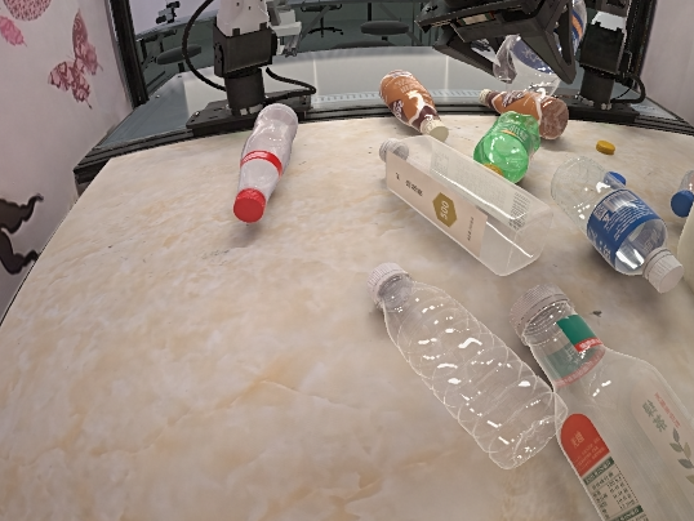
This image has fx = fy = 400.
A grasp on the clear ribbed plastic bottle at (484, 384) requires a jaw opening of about 44 mm.
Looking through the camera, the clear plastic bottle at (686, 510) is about 129 mm away.
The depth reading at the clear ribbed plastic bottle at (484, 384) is 188 mm.
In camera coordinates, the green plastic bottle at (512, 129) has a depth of 394 mm.
